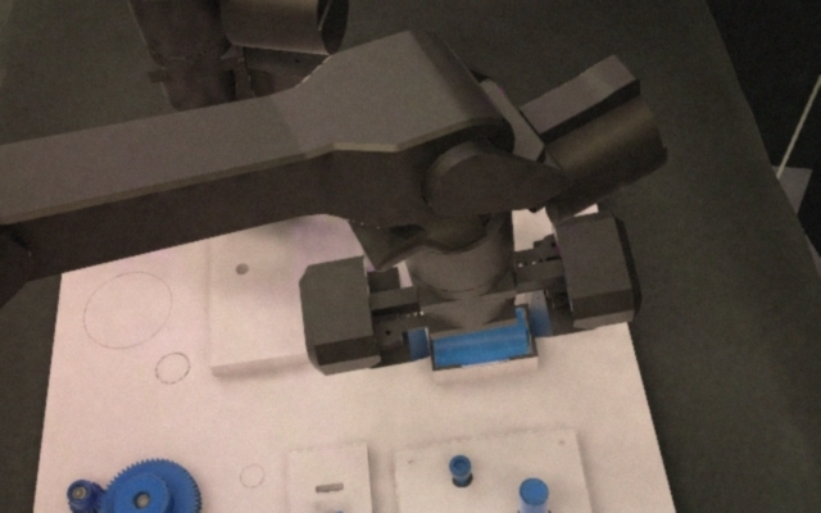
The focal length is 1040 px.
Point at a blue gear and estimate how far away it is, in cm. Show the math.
Pixel: (94, 489)
Opposite edges: (66, 496), (101, 496)
Span in pixels = 101 - 66 = 35 px
True span ≈ 2.0 cm
Depth = focal length · true span / span in pixels = 1040 · 2.0 / 35 = 59.4 cm
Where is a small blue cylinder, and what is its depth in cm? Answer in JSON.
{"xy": [457, 466], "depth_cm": 60.2}
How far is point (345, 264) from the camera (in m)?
0.586
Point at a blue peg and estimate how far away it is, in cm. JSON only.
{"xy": [539, 502], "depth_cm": 55.6}
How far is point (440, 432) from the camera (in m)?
0.640
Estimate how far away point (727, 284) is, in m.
0.701
